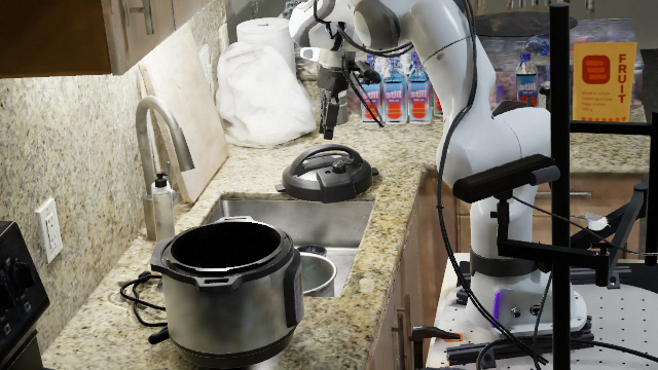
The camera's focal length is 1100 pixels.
- Relative to the camera, is the rice cooker located at 215,315 farther off than the spot at pixel 402,258?
- No.
- distance from camera to the spot at pixel 332,350? I need it in m.
- The spot at pixel 332,350 sits about 1.99 meters away.
- Compare the depth of the pressure cooker lid located at 321,186 and the burner knob located at 23,273; which is closer to the camera?
- That would be the burner knob.
- closer to camera: the spot at pixel 246,313 or the white plastic bag located at 262,90?
- The spot at pixel 246,313.
- Report the point-to-point distance between the pressure cooker lid located at 321,186 and the burner knob located at 23,273. I need it in m.
- Roughly 1.00 meters.
- The spot at pixel 427,148 is how far from the camera? I need it in m.
- Its depth is about 2.90 meters.
- Estimate the distance from the camera to the spot at pixel 459,168. I need it in m.
- The camera is 1.85 meters from the spot at pixel 459,168.
- How much distance separates the camera from the spot at pixel 189,168? I need it in m.
- That's 2.25 meters.
